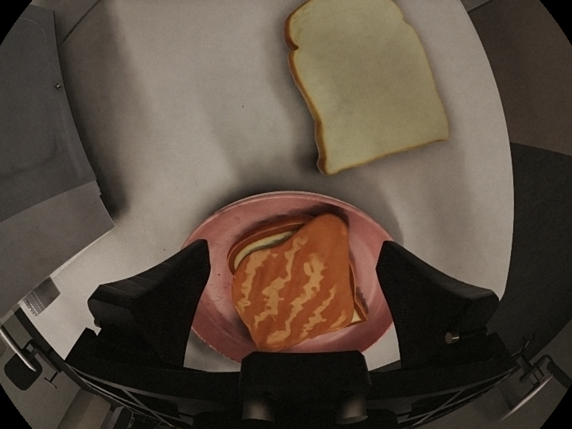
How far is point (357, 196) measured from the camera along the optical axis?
182 mm

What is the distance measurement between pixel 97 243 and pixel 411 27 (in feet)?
1.242

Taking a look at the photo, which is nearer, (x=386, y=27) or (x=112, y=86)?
(x=386, y=27)

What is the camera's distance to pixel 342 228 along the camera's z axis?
0.166m

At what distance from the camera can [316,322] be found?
0.200m

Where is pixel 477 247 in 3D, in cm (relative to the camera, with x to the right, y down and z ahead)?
(22.1, 3.8, 19.7)

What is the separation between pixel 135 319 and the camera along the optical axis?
0.055 metres

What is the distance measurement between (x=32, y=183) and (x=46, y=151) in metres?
0.034

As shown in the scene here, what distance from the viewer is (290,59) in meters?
0.131

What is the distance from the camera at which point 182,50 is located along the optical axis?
14.2 centimetres

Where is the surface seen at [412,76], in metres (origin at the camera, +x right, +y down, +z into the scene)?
(0.091, -0.100, 0.127)

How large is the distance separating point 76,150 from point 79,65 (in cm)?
10.6

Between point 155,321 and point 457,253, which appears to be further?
point 457,253

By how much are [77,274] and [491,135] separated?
1.811 feet

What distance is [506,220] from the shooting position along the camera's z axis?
18.4 centimetres

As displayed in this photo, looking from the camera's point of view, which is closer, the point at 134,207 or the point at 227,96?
the point at 227,96

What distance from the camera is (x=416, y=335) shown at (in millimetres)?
77

